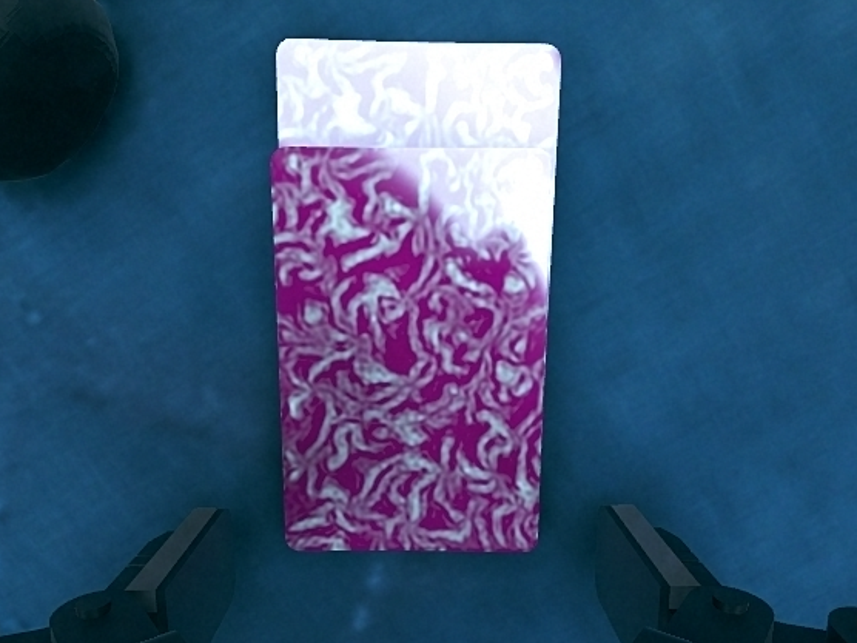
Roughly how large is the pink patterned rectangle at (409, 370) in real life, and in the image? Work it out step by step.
Actual span ≈ 8.8 cm
Edge pixels: (408, 550), (411, 148)
Apparent span = sqrt((411 - 408)^2 + (550 - 148)^2) = 402 px
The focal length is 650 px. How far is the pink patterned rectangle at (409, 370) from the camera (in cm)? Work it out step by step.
Depth = focal length * actual span / apparent span = 650 * 8.8 / 402 = 14.2 cm
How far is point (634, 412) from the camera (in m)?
0.146
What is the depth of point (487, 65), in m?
0.132
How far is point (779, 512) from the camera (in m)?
0.151
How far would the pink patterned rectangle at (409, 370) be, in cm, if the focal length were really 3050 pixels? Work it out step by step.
Depth = focal length * actual span / apparent span = 3050 * 8.8 / 402 = 66.8 cm
